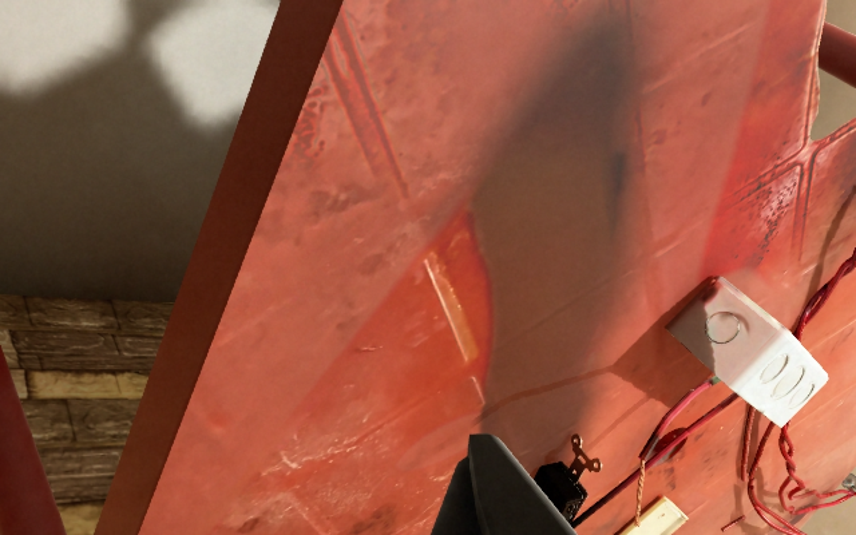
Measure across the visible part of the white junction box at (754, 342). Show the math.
Physical size ≈ 4.7 cm
Edges: (720, 380), (776, 319)
Apparent size = sqrt((776 - 720)^2 + (380 - 319)^2) = 83 px
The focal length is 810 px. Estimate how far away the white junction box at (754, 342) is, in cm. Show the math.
Depth = focal length * physical size / apparent size = 810 * 4.7 / 83 = 45.9 cm
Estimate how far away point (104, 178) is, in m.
1.075
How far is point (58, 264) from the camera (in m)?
1.115
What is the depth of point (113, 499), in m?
0.413
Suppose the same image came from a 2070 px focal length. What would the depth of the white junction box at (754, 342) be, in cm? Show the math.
Depth = focal length * physical size / apparent size = 2070 * 4.7 / 83 = 117.2 cm
